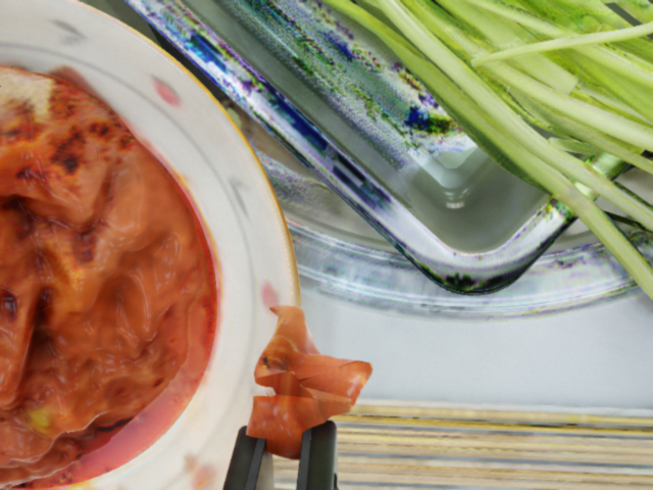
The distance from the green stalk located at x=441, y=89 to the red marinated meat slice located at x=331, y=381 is 13.8 cm.
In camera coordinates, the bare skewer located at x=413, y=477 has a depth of 30.9 cm.
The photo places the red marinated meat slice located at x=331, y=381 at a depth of 16.4 cm.
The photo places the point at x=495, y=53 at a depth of 24.5 cm.
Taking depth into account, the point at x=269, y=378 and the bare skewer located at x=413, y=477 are 17.9 cm apart.
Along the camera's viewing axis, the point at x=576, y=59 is 24.4 cm out.
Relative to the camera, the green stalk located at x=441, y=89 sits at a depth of 26.1 cm.
